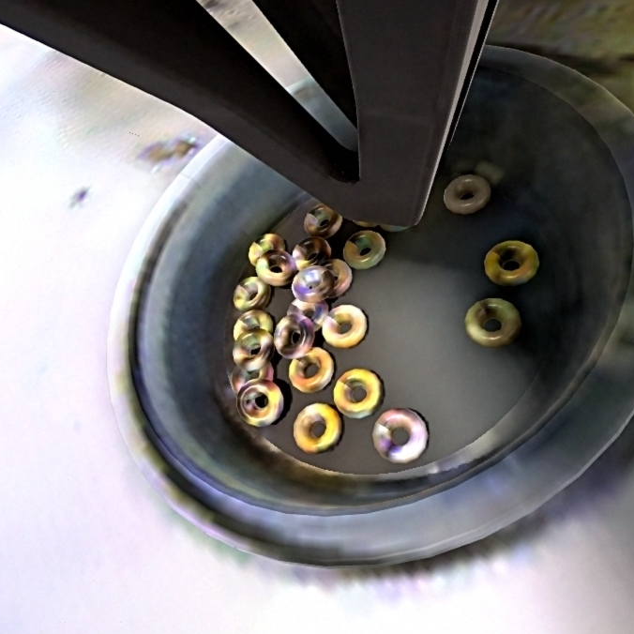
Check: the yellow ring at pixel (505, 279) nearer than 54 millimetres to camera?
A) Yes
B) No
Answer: B) No
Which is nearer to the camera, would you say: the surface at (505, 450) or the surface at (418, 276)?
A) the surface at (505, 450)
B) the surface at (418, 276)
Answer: A) the surface at (505, 450)
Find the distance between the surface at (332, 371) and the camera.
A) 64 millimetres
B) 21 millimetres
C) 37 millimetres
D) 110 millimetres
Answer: D) 110 millimetres
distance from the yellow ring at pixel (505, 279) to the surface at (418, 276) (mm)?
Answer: 21 millimetres
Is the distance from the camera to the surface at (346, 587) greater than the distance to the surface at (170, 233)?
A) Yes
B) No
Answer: B) No
